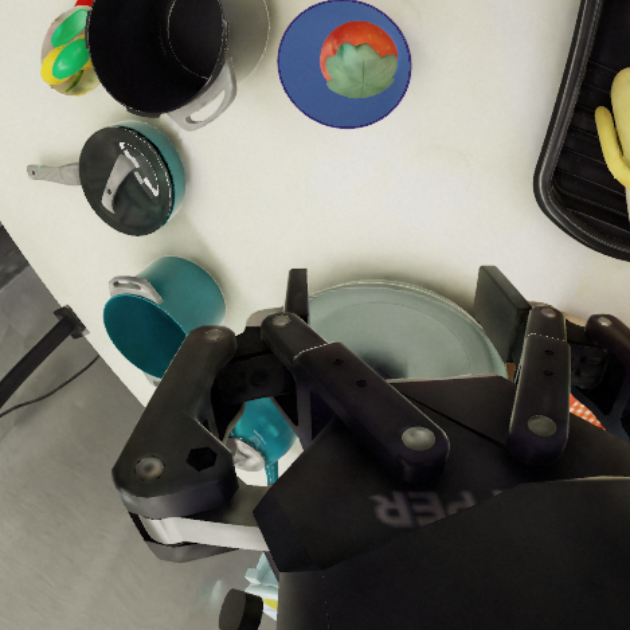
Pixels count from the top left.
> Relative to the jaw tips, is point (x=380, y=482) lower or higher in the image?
Lower.
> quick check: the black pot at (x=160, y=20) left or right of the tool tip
Left.
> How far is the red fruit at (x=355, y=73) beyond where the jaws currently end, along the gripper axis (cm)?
13.0 cm.
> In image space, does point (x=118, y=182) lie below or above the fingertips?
Above.
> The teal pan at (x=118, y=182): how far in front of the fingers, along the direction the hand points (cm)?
21.2 cm.
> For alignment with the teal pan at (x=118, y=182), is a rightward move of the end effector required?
No.
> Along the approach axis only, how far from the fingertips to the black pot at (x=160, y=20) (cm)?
21.8 cm.
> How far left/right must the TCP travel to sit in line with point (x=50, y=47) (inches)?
10.3 in to the left.
